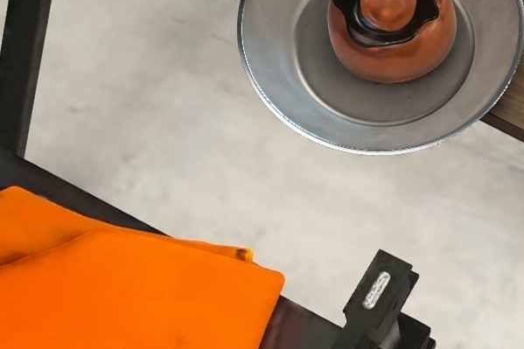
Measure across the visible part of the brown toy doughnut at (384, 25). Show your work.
Real size ≈ 6.1 cm
Edges: (328, 28), (453, 7)
Size in pixels = √((453 − 328)² + (28 − 7)²) = 127 px
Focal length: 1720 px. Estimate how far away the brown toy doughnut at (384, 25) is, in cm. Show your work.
Depth = focal length × real size ÷ size in pixels = 1720 × 6.1 ÷ 127 = 82.6 cm
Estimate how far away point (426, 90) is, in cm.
83.2
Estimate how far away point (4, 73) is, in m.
1.40
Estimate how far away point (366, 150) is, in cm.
79.4
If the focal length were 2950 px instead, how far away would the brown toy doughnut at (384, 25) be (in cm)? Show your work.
Depth = focal length × real size ÷ size in pixels = 2950 × 6.1 ÷ 127 = 141.7 cm
